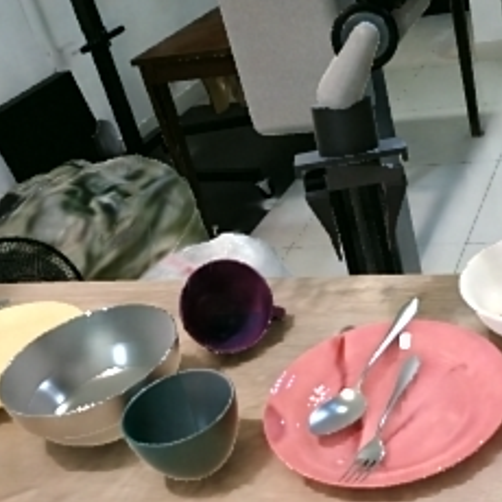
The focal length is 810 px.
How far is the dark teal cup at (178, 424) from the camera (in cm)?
69.9
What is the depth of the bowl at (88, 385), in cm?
78.7
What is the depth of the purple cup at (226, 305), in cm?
87.8
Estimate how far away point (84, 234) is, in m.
1.956
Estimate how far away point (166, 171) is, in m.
2.264
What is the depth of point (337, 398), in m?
0.747
